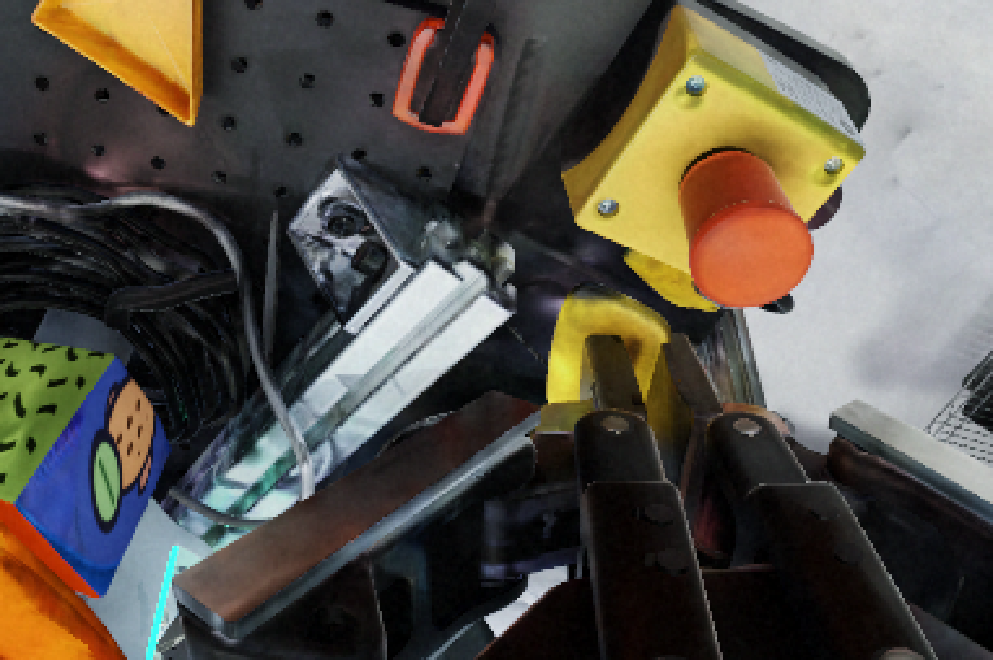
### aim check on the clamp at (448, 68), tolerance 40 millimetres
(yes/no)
No.

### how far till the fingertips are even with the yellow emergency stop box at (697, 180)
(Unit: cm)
About 9.3 centimetres.

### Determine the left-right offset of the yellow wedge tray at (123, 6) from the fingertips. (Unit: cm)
Left 15.3 centimetres.

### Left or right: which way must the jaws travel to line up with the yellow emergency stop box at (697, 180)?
Right.

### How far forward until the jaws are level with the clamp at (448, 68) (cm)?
About 11.8 centimetres.

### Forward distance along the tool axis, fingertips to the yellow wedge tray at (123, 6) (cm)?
About 12.7 centimetres.

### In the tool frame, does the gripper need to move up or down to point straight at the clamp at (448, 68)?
Up.

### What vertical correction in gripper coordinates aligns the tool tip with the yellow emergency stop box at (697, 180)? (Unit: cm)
Up 2.1 centimetres.

